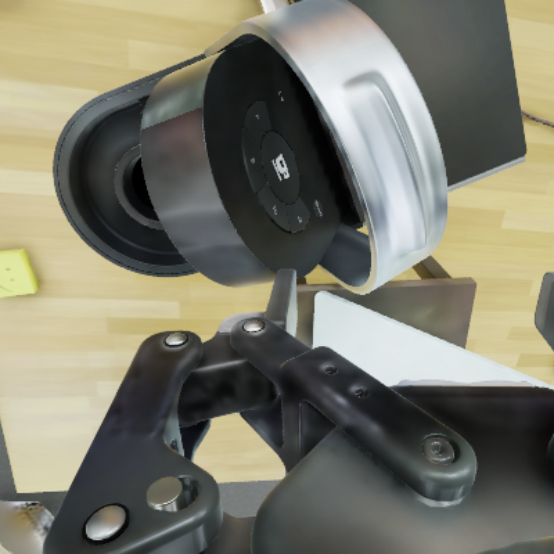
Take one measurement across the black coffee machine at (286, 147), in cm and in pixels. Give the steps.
Actual size ≈ 27.4 cm
Endpoints: (55, 147), (526, 147)
Size in pixels = 526 − 55 = 471 px
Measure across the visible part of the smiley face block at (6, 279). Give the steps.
Actual size ≈ 5.6 cm
Endpoints: (3, 250), (9, 296)
Size in pixels = √((9 − 3)² + (296 − 250)²) = 46 px
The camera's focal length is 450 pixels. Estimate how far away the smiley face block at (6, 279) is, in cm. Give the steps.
Depth = focal length × actual size / size in pixels = 450 × 5.6 / 46 = 54.8 cm
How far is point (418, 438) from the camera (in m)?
0.075
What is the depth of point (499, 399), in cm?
9.3
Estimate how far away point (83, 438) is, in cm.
66.7
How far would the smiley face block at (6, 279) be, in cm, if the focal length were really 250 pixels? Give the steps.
Depth = focal length × actual size / size in pixels = 250 × 5.6 / 46 = 30.4 cm
